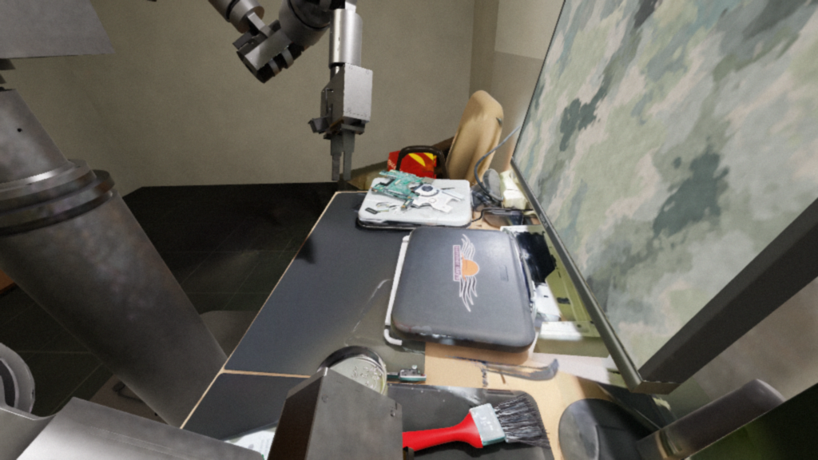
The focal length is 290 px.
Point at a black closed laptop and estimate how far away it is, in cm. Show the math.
Position in the image: (450, 301)
Endpoints: (399, 277), (536, 295)
Span in pixels = √((536 − 399)² + (295 − 277)²) = 138 px
True span ≈ 21.1 cm
Depth = focal length × true span ÷ span in pixels = 290 × 21.1 ÷ 138 = 44.3 cm
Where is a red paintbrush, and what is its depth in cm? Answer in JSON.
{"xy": [510, 426], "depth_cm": 30.5}
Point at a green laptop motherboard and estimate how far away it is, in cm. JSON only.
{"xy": [399, 180], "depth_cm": 76.3}
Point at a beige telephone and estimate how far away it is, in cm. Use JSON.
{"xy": [515, 200], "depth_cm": 61.4}
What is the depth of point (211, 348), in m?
0.647
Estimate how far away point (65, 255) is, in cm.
40.6
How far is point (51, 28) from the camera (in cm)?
37.5
